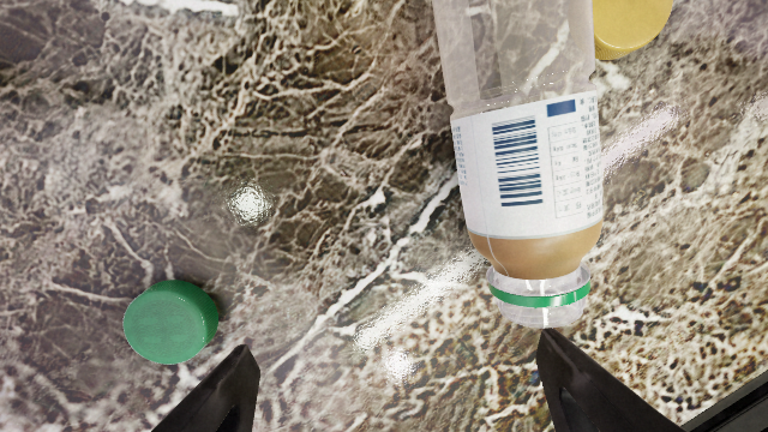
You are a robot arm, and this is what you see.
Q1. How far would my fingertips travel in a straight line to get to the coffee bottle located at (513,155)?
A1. 74 millimetres

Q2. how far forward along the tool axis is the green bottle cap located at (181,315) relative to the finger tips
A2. 48 millimetres

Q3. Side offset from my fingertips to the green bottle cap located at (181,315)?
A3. 98 millimetres to the left

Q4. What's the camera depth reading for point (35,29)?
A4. 142 millimetres

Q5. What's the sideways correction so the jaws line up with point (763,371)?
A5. 219 millimetres to the right

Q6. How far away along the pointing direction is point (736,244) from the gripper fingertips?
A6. 76 millimetres

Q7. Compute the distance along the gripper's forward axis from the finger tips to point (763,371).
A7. 48 millimetres

